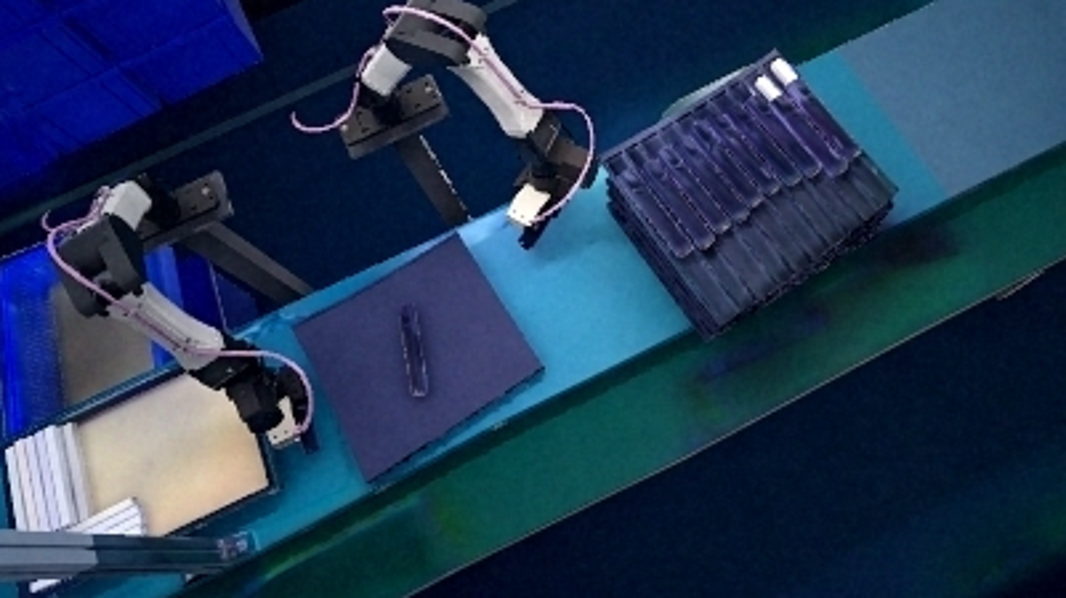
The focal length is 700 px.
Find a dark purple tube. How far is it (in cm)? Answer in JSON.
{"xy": [671, 235], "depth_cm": 118.6}
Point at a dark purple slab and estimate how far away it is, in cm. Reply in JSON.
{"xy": [346, 349], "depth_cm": 138.0}
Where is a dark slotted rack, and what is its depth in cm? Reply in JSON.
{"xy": [836, 203], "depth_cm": 122.3}
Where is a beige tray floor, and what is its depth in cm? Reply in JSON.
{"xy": [184, 421], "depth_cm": 136.6}
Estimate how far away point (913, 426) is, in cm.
204.2
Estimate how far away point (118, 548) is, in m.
1.03
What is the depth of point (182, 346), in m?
1.05
